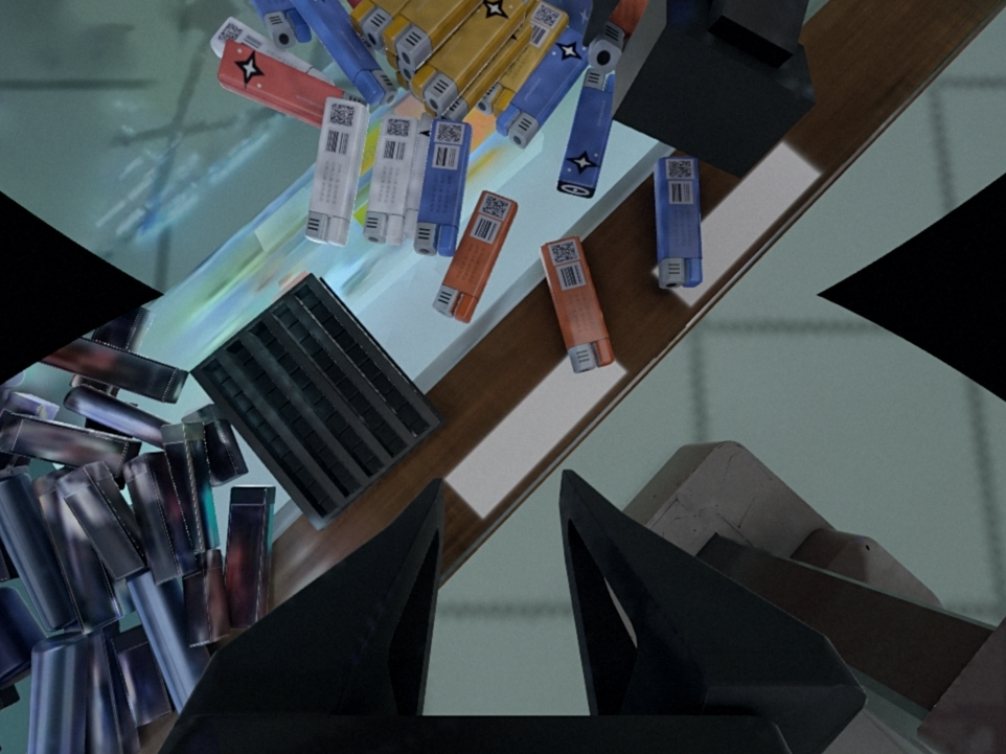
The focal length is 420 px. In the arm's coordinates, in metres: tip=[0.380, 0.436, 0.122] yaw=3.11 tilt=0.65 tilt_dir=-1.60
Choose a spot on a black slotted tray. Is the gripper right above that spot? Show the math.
Black slotted tray: pixel (370, 416)
Where the gripper would land: (496, 474)
Offset right in the image ≈ -0.077 m
Offset up in the image ≈ 0.036 m
Image right, in the arm's axes = (cos(yaw), sin(yaw)) = (cos(3.11), sin(3.11)) = (-1.000, 0.032)
Image up, in the arm's axes = (-sin(yaw), cos(yaw)) = (-0.032, -1.000)
Move = offset right × image right + offset up × image up = -0.077 × (-1.000, 0.032) + 0.036 × (-0.032, -1.000) = (0.076, -0.038) m
Goal = tip + move = (0.380, 0.436) + (0.076, -0.038) = (0.456, 0.398) m
Distance to move = √(0.076² + (-0.038)²) = 0.085 m
Lined up (within 0.02 m)? 0.085 ≥ 0.02, so no
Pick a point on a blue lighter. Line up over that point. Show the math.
Blue lighter: pixel (679, 213)
Where the gripper would land: (496, 474)
Offset right in the image ≈ 0.113 m
Offset up in the image ≈ 0.161 m
Image right, in the arm's axes = (cos(yaw), sin(yaw)) = (cos(3.11), sin(3.11)) = (-1.000, 0.032)
Image up, in the arm's axes = (-sin(yaw), cos(yaw)) = (-0.032, -1.000)
Move = offset right × image right + offset up × image up = 0.113 × (-1.000, 0.032) + 0.161 × (-0.032, -1.000) = (-0.118, -0.157) m
Goal = tip + move = (0.380, 0.436) + (-0.118, -0.157) = (0.262, 0.279) m
Distance to move = √((-0.118)² + (-0.157)²) = 0.196 m
Lined up to begin with (within 0.02 m)? 0.196 ≥ 0.02, so no
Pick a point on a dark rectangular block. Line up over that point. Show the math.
Dark rectangular block: pixel (164, 547)
Where the gripper would land: (496, 474)
Offset right in the image ≈ -0.177 m
Offset up in the image ≈ -0.037 m
Image right, in the arm's axes = (cos(yaw), sin(yaw)) = (cos(3.11), sin(3.11)) = (-1.000, 0.032)
Image up, in the arm's axes = (-sin(yaw), cos(yaw)) = (-0.032, -1.000)
Move = offset right × image right + offset up × image up = -0.177 × (-1.000, 0.032) + (-0.037) × (-0.032, -1.000) = (0.178, 0.031) m
Goal = tip + move = (0.380, 0.436) + (0.178, 0.031) = (0.558, 0.467) m
Distance to move = √(0.178² + 0.031²) = 0.181 m
Lined up to begin with (within 0.02 m)? 0.181 ≥ 0.02, so no
